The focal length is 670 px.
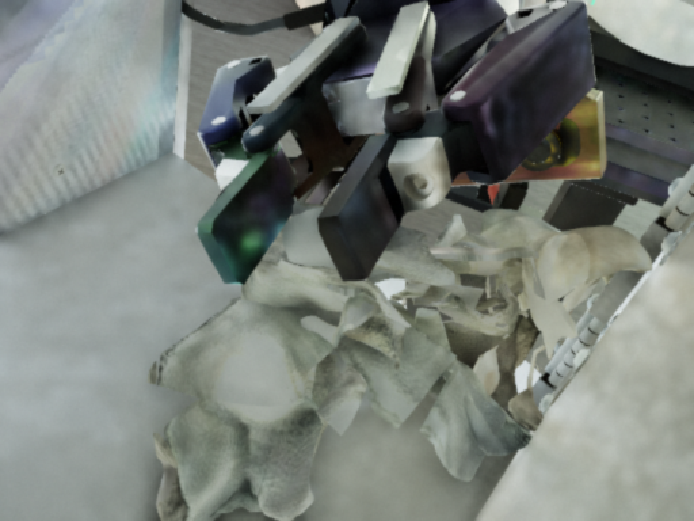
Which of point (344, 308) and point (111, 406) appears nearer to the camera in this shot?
point (344, 308)

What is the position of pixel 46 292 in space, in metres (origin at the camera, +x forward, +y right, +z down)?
(0.290, -0.129, 0.014)

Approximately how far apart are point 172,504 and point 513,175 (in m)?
0.208

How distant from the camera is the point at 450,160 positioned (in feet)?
0.603

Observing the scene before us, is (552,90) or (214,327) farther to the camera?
(214,327)

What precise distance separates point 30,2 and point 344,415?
192mm

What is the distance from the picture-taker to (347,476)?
0.857ft

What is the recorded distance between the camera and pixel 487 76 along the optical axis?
0.181 m

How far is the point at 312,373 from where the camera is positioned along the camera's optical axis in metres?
0.226

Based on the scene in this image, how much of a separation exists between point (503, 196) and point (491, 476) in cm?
38.4

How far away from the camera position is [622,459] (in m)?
0.089

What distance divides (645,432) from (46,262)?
0.908ft

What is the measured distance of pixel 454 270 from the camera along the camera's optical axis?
0.260m

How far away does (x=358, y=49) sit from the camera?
0.236 m

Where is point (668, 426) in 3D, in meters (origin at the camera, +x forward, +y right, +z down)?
(0.077, 0.037, 0.019)

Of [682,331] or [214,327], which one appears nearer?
[682,331]

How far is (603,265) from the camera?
0.760 ft
